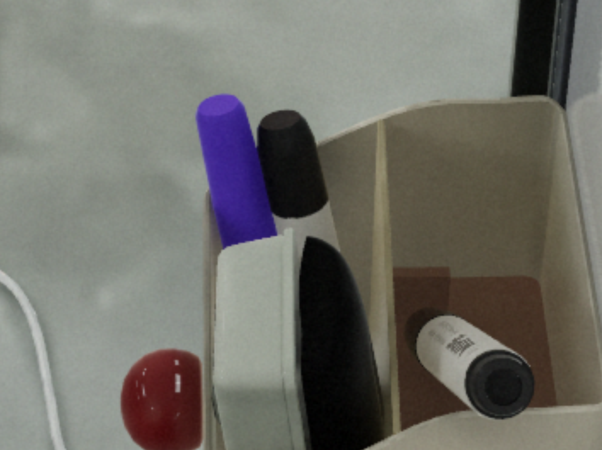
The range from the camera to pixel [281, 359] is 57.3 cm.
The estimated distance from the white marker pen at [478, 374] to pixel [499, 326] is 15.2 cm.
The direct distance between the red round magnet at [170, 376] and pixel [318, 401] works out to 8.0 cm.
